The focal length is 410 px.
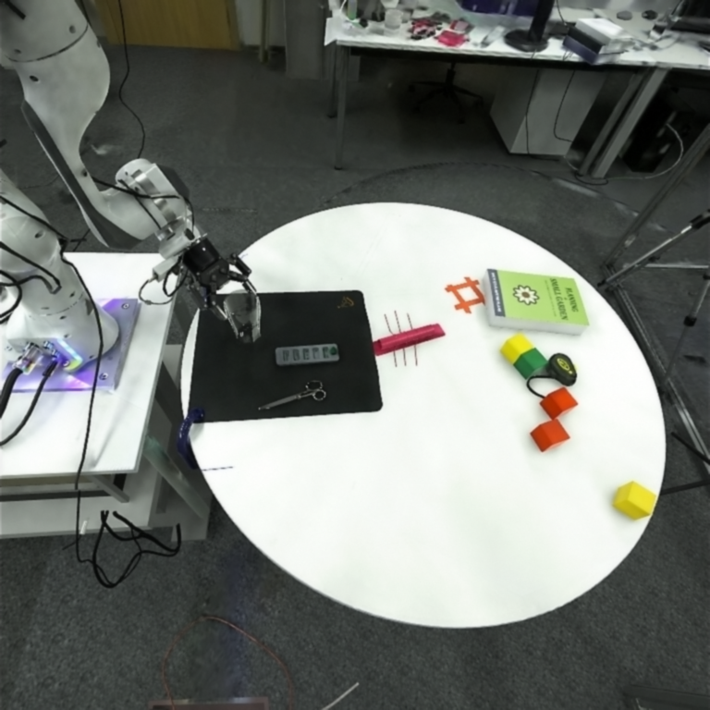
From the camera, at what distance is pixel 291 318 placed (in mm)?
1064

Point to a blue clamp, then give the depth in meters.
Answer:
(189, 453), 0.889 meters

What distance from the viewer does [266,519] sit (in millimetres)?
793

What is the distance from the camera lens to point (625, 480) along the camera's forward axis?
0.905 meters

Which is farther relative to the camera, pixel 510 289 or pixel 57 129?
pixel 510 289

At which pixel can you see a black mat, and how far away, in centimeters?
[238, 365], 97.4 centimeters

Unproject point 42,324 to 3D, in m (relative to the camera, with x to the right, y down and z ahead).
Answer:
(-0.610, -0.059, 0.804)

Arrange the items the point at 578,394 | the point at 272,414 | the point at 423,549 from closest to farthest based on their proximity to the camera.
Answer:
the point at 423,549
the point at 272,414
the point at 578,394

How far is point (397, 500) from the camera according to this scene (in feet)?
2.741

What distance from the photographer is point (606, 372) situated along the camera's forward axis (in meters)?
1.068

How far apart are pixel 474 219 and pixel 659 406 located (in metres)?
0.764

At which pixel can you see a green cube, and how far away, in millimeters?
(527, 366), 1005 millimeters

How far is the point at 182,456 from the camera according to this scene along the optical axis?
0.869 metres

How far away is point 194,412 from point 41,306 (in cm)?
33.9

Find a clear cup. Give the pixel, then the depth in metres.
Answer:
(244,327), 0.947 metres

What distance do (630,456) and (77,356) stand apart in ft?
4.046

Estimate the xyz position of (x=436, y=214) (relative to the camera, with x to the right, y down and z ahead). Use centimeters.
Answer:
(27.1, -46.4, 136.8)

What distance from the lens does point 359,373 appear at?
39.04 inches

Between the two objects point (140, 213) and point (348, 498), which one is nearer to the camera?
point (140, 213)

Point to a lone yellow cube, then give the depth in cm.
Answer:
(628,498), 83.0 cm

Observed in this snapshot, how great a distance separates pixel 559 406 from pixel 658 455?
0.848ft

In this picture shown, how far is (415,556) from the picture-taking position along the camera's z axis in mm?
780

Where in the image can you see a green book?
(506, 299)
